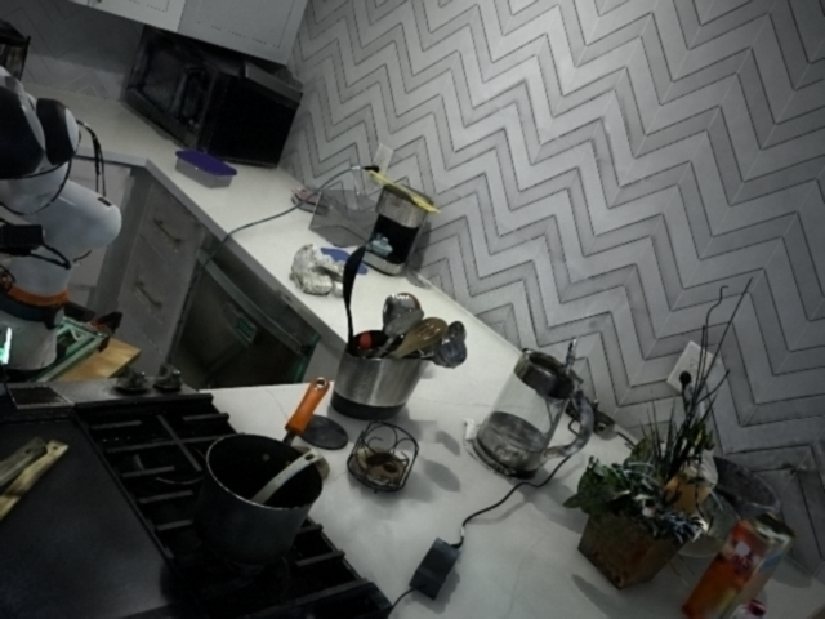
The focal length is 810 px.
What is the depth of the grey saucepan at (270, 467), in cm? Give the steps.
Real size: about 16.9 cm
Edge pixels: (206, 454), (322, 479)
Size in pixels = sqrt((322 - 206)^2 + (479 - 454)^2) = 119 px
Depth = focal length * real size / size in pixels = 810 * 16.9 / 119 = 115.0 cm
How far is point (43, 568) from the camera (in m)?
0.989
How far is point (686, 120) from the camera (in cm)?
206.9
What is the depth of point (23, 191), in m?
1.433
